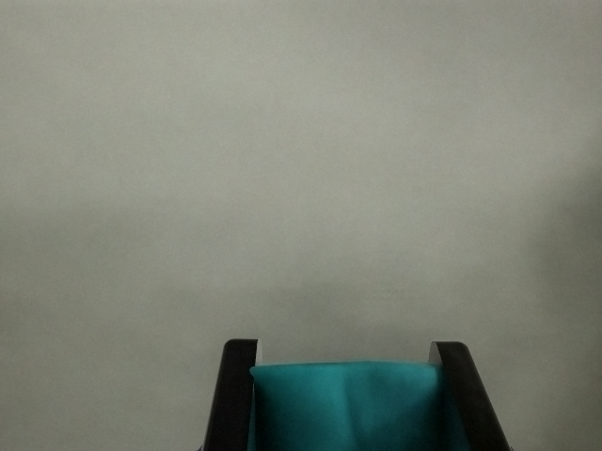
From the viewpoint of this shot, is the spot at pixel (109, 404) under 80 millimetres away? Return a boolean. false
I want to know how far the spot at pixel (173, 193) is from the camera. ~166 millimetres
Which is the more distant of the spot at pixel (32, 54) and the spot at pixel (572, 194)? the spot at pixel (572, 194)
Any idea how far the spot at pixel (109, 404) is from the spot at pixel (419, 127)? ~127 millimetres
